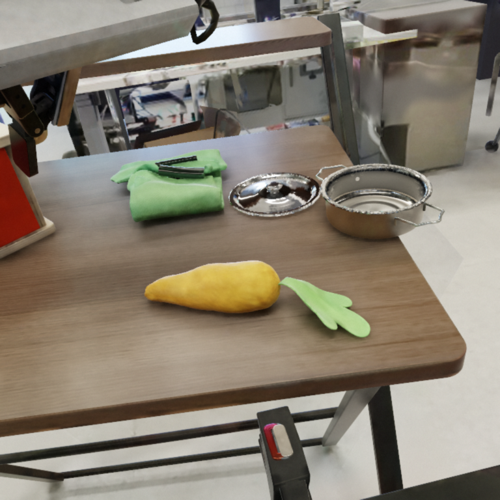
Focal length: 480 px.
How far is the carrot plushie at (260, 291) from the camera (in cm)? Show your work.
Actual span ≈ 3.5 cm
Endpoints: (257, 310), (265, 263)
Apparent span = sqrt((265 - 257)^2 + (310 - 263)^2) = 48 px
Distance from the camera = focal length * actual span / apparent span = 480 * 3.5 / 48 = 35.0 cm
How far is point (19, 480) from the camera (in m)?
1.051
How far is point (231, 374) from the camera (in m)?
0.314
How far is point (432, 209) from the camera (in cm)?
179.4
